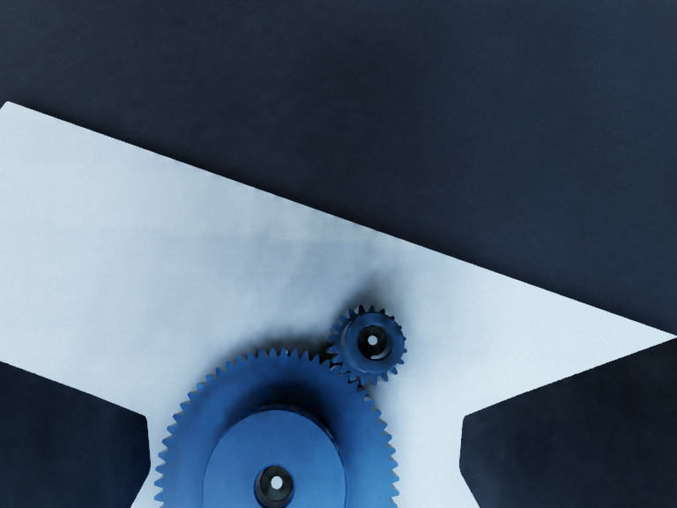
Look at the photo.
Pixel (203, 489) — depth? 7.8 cm.
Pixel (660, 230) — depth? 14.3 cm.
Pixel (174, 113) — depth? 13.8 cm.
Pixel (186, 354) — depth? 10.6 cm.
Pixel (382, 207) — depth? 13.5 cm.
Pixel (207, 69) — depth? 14.6 cm.
